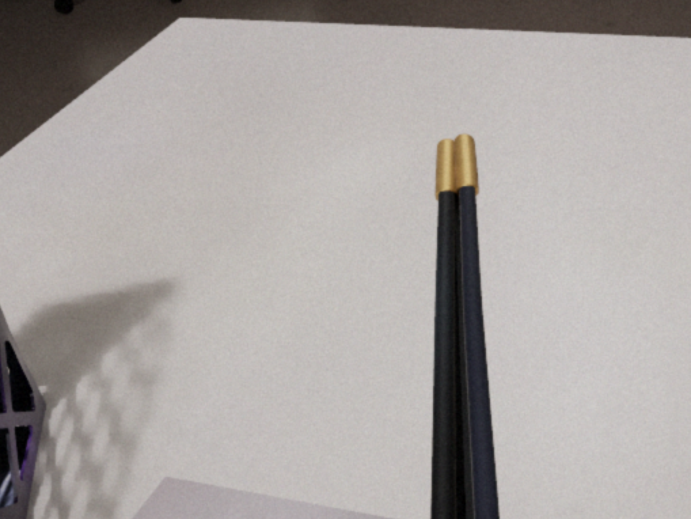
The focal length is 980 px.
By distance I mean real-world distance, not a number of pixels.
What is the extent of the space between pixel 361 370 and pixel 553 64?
394 millimetres

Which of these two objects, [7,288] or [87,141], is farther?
[87,141]

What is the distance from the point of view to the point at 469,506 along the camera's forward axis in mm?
155

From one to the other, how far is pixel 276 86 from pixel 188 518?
1.552 ft

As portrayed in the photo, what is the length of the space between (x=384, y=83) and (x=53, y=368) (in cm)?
38.4

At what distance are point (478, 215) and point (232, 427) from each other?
0.229 m

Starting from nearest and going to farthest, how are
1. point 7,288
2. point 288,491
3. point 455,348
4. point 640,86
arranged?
1. point 455,348
2. point 288,491
3. point 7,288
4. point 640,86

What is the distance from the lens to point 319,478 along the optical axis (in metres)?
0.507

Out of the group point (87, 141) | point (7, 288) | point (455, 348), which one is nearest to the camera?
point (455, 348)

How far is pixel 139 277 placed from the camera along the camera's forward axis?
0.678 meters

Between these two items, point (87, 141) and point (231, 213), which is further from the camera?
point (87, 141)

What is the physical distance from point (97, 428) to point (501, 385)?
225 millimetres

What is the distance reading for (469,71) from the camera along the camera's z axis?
0.848 metres

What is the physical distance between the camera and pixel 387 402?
541mm

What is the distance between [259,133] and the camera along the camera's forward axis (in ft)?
2.674

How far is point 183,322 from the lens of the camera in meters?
0.630

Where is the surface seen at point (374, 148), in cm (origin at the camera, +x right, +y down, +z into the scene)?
(2.3, -8.6, 76.6)

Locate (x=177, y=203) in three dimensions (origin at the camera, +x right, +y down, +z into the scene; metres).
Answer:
(-0.123, -0.042, 0.748)

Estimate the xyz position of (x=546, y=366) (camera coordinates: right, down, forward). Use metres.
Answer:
(0.112, 0.060, 0.541)

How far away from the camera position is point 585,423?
503 mm

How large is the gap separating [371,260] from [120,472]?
20.7 cm

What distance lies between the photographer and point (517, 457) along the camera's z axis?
0.493m
